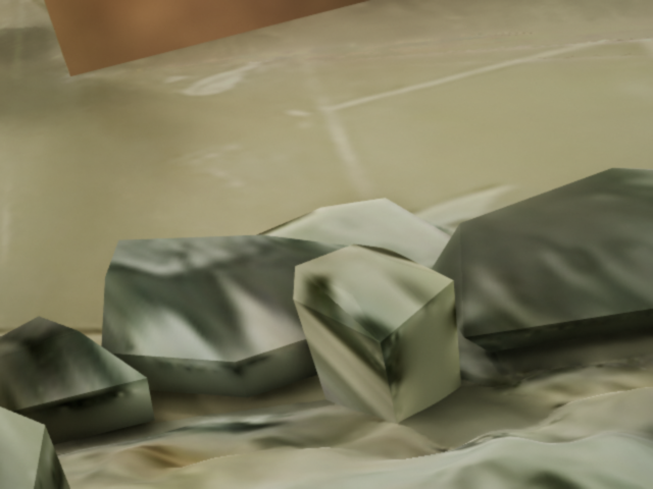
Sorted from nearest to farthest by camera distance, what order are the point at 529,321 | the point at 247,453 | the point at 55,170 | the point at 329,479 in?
the point at 329,479, the point at 247,453, the point at 529,321, the point at 55,170

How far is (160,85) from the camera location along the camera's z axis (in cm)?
76.9

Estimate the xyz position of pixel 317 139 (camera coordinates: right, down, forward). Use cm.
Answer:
(-0.5, -6.3, 66.7)

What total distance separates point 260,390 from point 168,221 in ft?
0.54

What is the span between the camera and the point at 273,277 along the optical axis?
0.49 metres

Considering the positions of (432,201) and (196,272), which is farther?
(432,201)

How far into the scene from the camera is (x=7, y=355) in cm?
47.9

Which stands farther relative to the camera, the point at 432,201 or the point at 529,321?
the point at 432,201

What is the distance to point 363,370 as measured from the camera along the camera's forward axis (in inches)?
17.25

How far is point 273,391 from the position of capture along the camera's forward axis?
489 millimetres

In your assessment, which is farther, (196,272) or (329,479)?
(196,272)

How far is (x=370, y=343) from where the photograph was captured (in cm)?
42.2

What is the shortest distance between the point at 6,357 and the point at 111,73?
36.3 centimetres

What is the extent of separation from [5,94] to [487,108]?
1.173ft

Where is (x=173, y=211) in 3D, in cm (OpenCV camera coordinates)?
(-8.6, -1.9, 62.8)

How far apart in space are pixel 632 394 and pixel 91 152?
41.1cm

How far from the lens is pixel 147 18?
2.613 feet

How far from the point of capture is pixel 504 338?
18.69 inches

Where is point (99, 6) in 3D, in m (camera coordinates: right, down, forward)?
(-0.160, -0.168, 0.785)

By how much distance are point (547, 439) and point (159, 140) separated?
0.38m

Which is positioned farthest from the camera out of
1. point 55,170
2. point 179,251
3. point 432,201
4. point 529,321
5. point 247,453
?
point 55,170

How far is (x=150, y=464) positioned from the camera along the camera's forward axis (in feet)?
1.39
